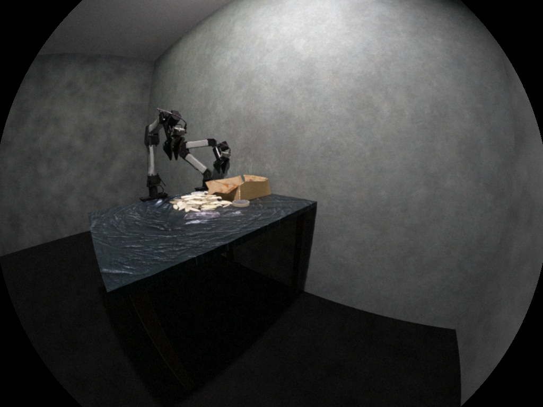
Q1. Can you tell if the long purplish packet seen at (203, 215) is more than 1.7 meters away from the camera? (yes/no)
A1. no

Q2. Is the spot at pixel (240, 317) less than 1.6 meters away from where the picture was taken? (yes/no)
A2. yes

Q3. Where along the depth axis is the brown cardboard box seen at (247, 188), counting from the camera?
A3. 1.116 meters

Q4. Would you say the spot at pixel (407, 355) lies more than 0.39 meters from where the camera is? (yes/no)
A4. yes

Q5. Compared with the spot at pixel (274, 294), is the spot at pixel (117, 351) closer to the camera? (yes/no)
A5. yes

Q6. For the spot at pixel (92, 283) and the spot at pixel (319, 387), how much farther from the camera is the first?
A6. 0.454 meters

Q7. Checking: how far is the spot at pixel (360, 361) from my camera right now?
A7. 0.703 meters

